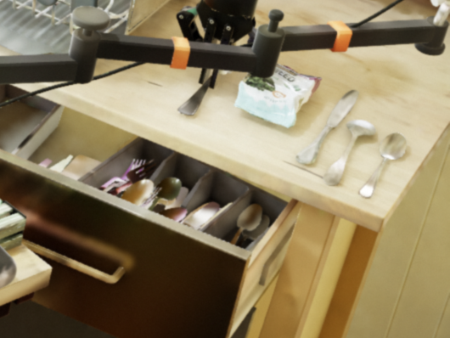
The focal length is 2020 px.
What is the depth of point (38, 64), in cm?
205.5
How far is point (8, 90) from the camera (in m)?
3.024
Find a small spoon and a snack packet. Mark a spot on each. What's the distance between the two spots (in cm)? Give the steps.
Small spoon: at (390, 143), depth ≈ 276.9 cm
Snack packet: at (263, 103), depth ≈ 274.6 cm
Offset in the image plane ≈ 18.3 cm
Depth offset = 276.9 - 274.6 = 2.3 cm
Total distance = √(offset in the image plane² + depth offset²) = √(18.3² + 2.3²) = 18.4 cm
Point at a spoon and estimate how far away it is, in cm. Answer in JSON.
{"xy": [360, 129], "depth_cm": 276.5}
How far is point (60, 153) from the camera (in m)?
2.955
